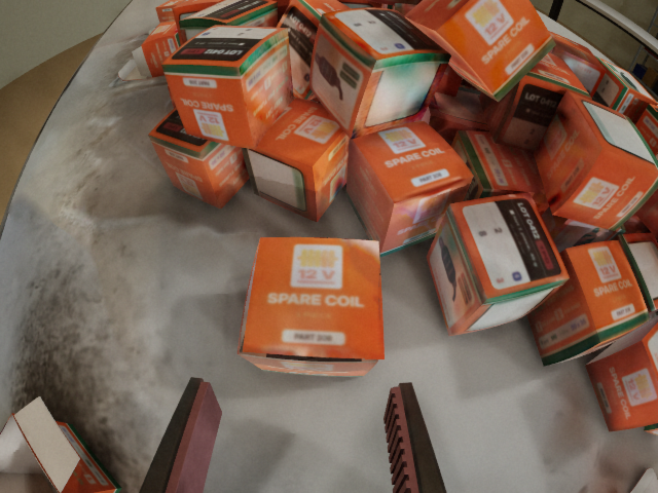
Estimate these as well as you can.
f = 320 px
lateral correction for the closed orange box located at (604,309) (inches; count right as positive) = 5
tip-to-point (470,156) offset (inches; count right and up and forward as positive) = (3, 2, 4)
L/R offset from the fingertips to point (367,165) (inches; use signs: + is right) = 1
in-plane offset from the tool axis to point (415,212) (inches; count right and up as positive) = (2, 1)
axial distance tip to point (367,165) (inches) = 3
